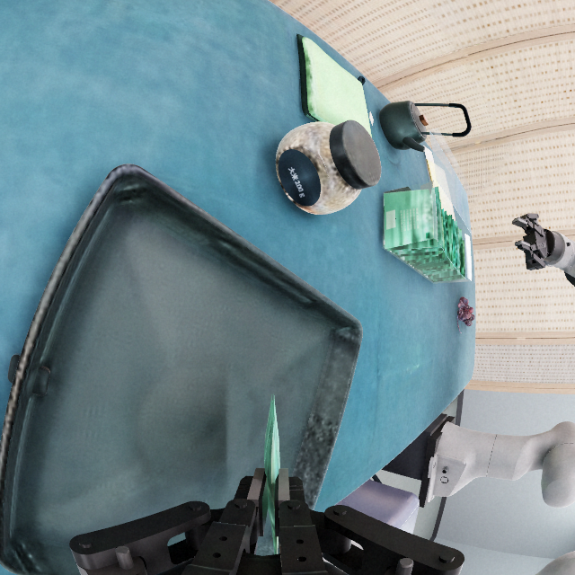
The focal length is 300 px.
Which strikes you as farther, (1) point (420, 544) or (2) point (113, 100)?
(2) point (113, 100)

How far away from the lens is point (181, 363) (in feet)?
0.665

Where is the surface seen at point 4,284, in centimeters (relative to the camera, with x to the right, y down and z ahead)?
(-16.7, -0.2, 12.1)

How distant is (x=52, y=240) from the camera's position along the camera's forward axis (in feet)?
0.473

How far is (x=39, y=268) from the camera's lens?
13.8 cm

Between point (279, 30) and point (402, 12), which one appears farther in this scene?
point (402, 12)

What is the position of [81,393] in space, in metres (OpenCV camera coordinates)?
(-0.130, 0.067, 0.149)

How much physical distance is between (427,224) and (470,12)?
699 millimetres

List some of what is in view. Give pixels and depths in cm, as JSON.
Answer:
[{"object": "dark kettle", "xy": [395, 130], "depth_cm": 44.6}, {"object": "glass jar", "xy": [304, 188], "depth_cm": 26.4}, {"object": "clear box", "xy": [433, 260], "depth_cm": 42.3}, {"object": "green tea sachet", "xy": [406, 211], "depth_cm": 39.9}]

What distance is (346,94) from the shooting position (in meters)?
0.358

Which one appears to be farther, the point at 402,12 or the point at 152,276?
the point at 402,12

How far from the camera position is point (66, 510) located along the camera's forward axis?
12.4 cm

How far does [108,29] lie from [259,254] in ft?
0.795

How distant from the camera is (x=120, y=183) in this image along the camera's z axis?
0.153m

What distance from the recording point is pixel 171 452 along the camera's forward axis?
188mm

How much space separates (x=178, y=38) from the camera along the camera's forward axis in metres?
0.200

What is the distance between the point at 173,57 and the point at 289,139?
0.447 feet

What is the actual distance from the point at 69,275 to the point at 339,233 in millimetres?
286
